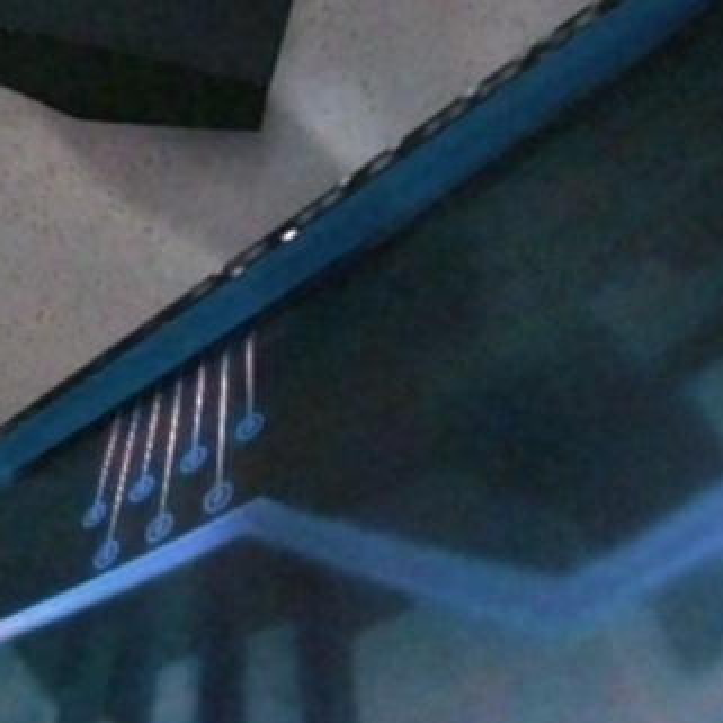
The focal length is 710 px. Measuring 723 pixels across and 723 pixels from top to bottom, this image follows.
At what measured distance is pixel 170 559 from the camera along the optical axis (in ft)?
1.016

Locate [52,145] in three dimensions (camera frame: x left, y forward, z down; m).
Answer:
(0.164, 0.342, -0.114)

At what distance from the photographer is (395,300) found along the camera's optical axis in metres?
0.357

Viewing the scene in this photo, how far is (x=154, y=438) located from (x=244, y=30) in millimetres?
235

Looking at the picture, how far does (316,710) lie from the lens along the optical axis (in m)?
0.208

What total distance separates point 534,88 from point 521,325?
158 mm

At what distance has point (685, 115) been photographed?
0.305 meters

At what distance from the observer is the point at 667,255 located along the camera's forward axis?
0.257 meters

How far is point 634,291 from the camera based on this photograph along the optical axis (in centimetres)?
25.6

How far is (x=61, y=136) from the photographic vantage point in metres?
0.341

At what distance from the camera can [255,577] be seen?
27.0cm

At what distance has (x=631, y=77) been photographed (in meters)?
0.360

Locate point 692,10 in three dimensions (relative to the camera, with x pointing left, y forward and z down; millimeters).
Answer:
(-210, 365, -200)

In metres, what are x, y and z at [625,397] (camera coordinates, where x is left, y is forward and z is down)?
(-0.088, 0.227, 0.014)
